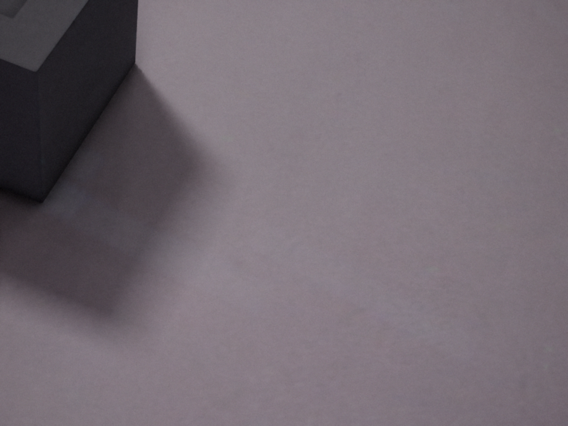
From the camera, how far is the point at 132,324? 48.3 centimeters
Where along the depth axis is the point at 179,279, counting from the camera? 49.8 centimeters
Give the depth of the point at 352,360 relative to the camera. 48.7 centimeters
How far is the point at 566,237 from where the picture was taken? 53.7 centimeters
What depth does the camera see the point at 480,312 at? 50.8 centimeters
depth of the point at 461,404 48.1 centimeters
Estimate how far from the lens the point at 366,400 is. 47.7 centimeters
